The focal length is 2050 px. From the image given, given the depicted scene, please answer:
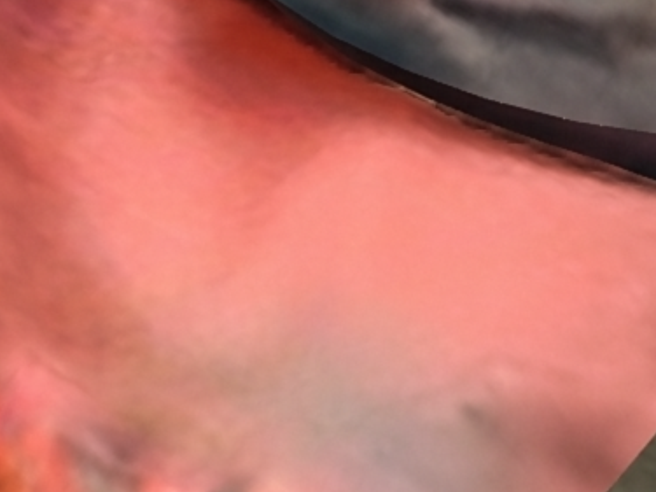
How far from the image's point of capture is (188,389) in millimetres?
231

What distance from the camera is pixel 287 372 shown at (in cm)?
23.3

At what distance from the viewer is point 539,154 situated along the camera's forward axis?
0.263 m

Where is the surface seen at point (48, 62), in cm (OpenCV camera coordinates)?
(-3.6, -2.4, 26.3)

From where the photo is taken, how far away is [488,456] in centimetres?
22.7

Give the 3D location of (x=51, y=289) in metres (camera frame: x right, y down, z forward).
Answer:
(-0.032, 0.005, 0.238)

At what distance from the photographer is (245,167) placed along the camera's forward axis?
0.256 meters

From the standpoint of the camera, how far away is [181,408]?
22.8 cm

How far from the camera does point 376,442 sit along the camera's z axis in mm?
221

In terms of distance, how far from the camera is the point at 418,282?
0.793 feet

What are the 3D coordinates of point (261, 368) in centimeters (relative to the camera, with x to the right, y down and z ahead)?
(-0.8, 1.4, 23.4)

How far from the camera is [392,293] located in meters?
0.239
